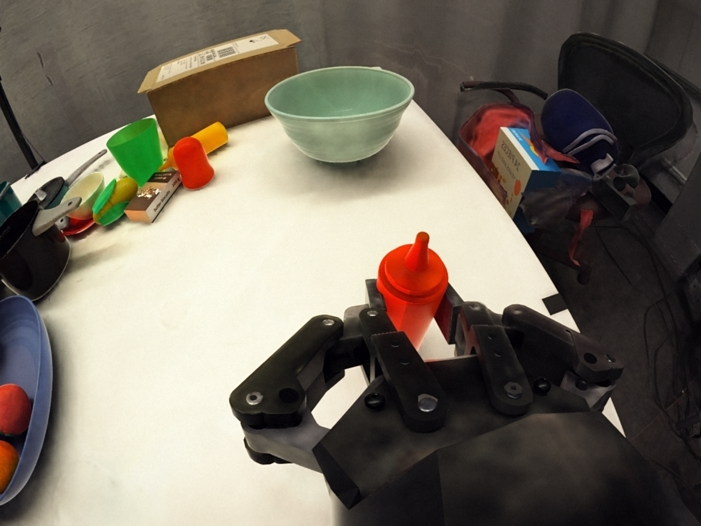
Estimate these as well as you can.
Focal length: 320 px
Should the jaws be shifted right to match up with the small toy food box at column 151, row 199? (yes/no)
No
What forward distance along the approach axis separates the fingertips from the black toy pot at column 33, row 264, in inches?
Roughly 2.8 inches ahead of the tips.
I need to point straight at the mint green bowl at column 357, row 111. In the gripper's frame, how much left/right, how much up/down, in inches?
Move the gripper 0.6 inches left and 5.2 inches up.
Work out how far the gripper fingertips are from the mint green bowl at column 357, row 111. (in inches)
The mint green bowl at column 357, row 111 is 12.3 inches away.
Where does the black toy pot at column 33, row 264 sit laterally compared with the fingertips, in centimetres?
My estimate is 40.0 centimetres left.
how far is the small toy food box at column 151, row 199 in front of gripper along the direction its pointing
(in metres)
0.178 metres.
